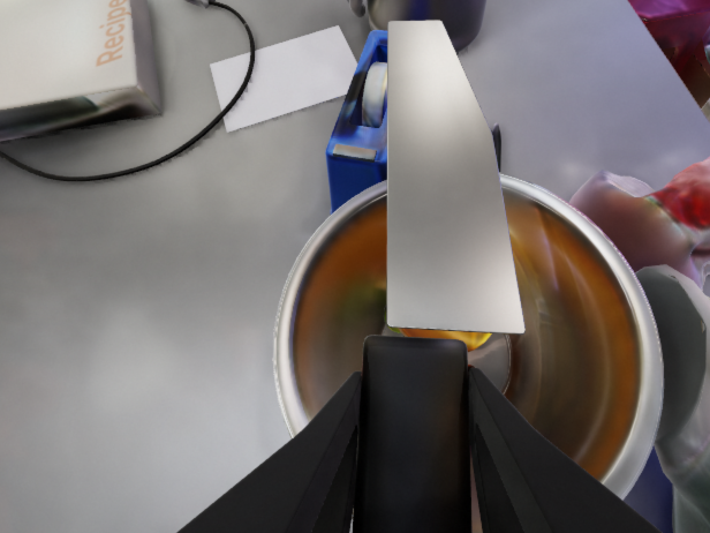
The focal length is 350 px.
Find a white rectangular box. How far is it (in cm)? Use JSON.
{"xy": [15, 83], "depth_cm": 33.7}
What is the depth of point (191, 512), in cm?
22.8
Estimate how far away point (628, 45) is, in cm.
38.3
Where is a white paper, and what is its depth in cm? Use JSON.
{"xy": [312, 79], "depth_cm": 37.8}
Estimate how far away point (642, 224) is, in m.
0.208
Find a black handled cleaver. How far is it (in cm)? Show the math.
Position in the image: (432, 207)
Edges: (387, 177), (499, 177)
Apparent size = 499 - 387 = 112 px
Real size ~ 4.4 cm
Distance from the camera = focal length * real size / apparent size = 350 * 4.4 / 112 = 13.8 cm
